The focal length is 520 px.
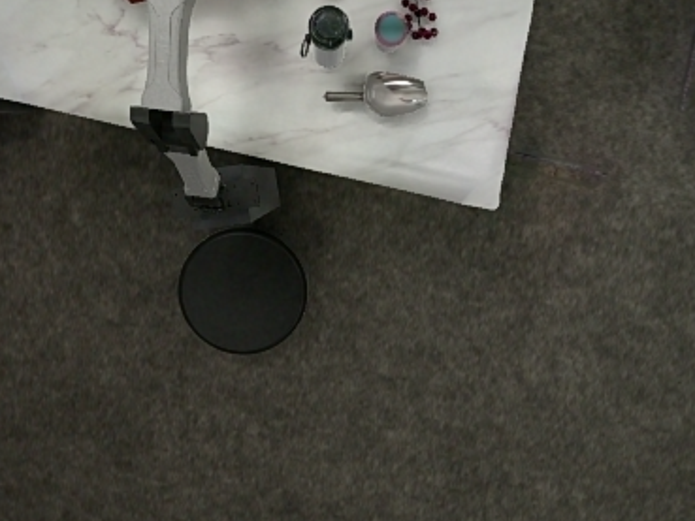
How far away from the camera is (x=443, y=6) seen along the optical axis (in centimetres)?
118.0

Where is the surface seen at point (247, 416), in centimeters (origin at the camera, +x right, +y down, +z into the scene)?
(-39.5, 61.7, 209.1)

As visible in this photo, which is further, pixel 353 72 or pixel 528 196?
pixel 528 196

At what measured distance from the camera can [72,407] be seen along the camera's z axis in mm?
2065

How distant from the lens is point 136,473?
6.943 ft

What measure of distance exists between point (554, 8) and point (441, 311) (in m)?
1.185

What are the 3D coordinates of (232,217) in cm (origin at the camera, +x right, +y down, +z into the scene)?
(-27.5, -10.4, 124.6)

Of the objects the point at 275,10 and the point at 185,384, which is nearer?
the point at 275,10

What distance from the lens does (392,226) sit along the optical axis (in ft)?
6.509

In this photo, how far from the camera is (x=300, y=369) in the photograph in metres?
2.065

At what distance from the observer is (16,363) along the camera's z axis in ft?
6.660

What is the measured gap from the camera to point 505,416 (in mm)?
2120

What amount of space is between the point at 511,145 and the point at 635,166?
0.478 metres

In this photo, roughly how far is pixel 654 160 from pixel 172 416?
209.6 cm

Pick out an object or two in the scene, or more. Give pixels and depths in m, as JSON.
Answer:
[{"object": "silver metal scoop", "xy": [390, 93], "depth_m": 1.205}, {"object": "clear container", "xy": [330, 25], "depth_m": 0.984}]

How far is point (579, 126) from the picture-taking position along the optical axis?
1943mm

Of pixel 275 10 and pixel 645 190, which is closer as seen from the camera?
pixel 275 10

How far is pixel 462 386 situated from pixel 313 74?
55.01 inches
